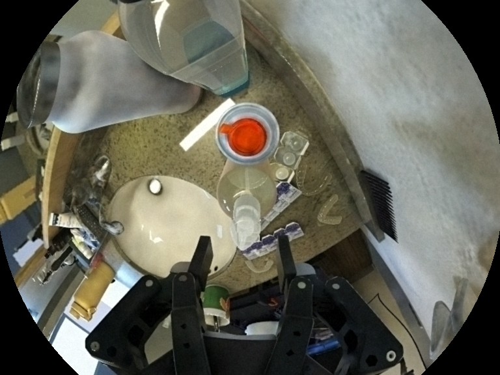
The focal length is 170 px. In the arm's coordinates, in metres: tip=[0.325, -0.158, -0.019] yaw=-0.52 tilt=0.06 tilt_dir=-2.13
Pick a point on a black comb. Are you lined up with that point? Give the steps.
Black comb: at (381, 193)
Going straight down, the gripper lands at: (244, 227)
Gap right in the picture ≈ 0.193 m
Gap up in the picture ≈ -0.001 m
Picture right, in the arm's axes = (cos(yaw), sin(yaw)) = (cos(-0.52), sin(-0.52)) = (0.868, -0.497)
Picture up, in the arm's axes = (-sin(yaw), cos(yaw)) = (0.497, 0.868)
Move = gap right × picture right + gap up × picture up = 0.193 × (0.868, -0.497) + (-0.001) × (0.497, 0.868) = (0.167, -0.097) m
Goal = tip + move = (0.325, -0.158) + (0.167, -0.097) = (0.492, -0.255) m
Length of the move = √(0.167² + (-0.097)²) = 0.193 m
Lined up (within 0.02 m)? 0.193 ≥ 0.02, so no
